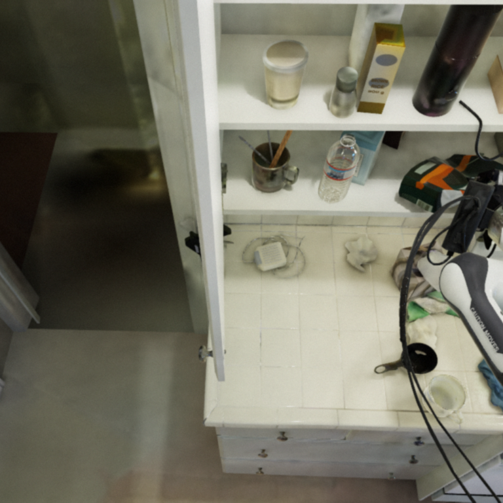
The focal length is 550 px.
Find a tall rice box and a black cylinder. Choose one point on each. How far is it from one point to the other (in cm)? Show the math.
Tall rice box: at (388, 38), depth ≈ 89.8 cm
Black cylinder: at (470, 41), depth ≈ 86.7 cm
Offset across the image ≈ 12.1 cm
Depth offset = 89.8 - 86.7 = 3.1 cm
Distance = sqrt(offset across the image^2 + depth offset^2) = sqrt(12.1^2 + 3.1^2) = 12.5 cm
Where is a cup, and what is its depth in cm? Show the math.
Position in the image: (279, 76)
Edges: (272, 107), (290, 40)
Size in the image = sqrt((290 - 272)^2 + (107 - 40)^2) = 69 px
Actual size ≈ 12.0 cm
Distance from the camera = focal length * actual size / size in the image = 550 * 12.0 / 69 = 95.7 cm
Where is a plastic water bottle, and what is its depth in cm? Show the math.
Position in the image: (336, 183)
Edges: (324, 163), (354, 173)
Size in the image = sqrt((354 - 324)^2 + (173 - 163)^2) = 32 px
Actual size ≈ 6.3 cm
Distance from the camera = focal length * actual size / size in the image = 550 * 6.3 / 32 = 108.3 cm
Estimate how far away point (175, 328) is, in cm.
255.1
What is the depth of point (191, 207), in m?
1.676
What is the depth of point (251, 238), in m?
1.718
